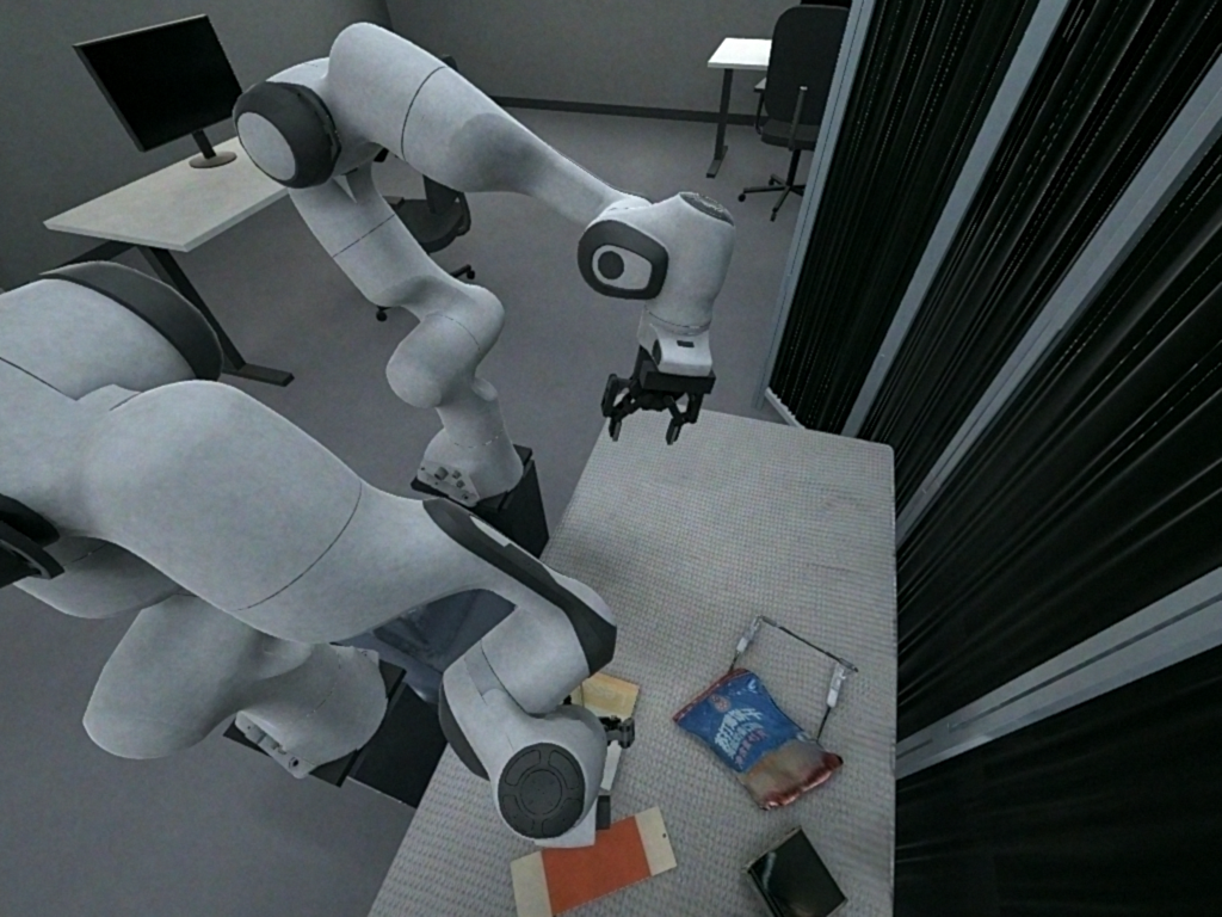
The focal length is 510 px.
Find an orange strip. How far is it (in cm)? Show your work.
Pixel: (634, 841)
Opposite edges: (514, 895), (668, 837)
Span in pixels = √((668 - 514)² + (895 - 837)²) = 165 px
True span ≈ 20.8 cm
Depth = focal length · true span / span in pixels = 510 · 20.8 / 165 = 64.3 cm
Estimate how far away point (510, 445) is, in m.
1.04
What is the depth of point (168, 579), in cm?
43.0
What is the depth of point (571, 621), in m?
0.46
